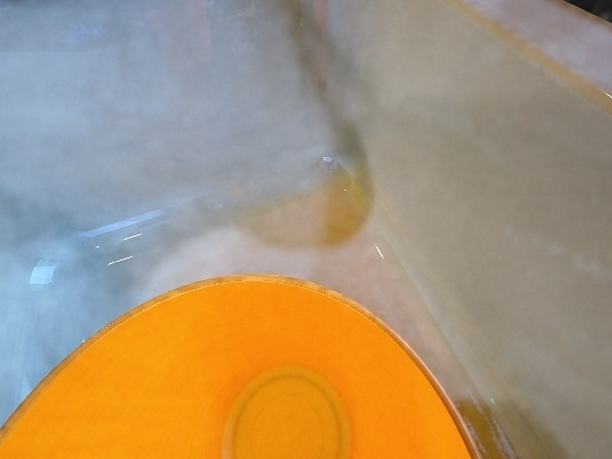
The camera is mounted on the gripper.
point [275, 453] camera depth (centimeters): 10
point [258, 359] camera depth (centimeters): 10
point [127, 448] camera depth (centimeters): 6
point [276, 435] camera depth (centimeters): 10
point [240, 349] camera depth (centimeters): 9
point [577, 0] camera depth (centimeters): 10
